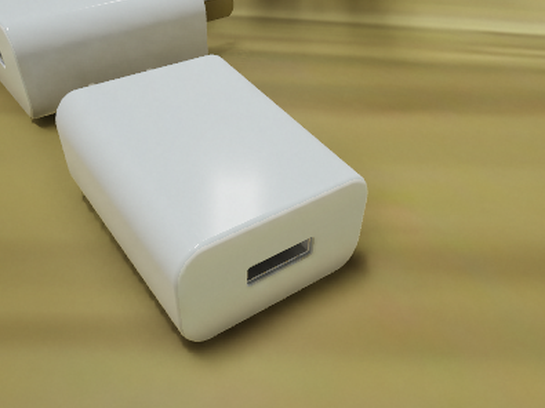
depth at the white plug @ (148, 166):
4 inches
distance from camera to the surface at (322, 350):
4 inches
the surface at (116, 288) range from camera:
4 inches
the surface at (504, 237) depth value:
4 inches
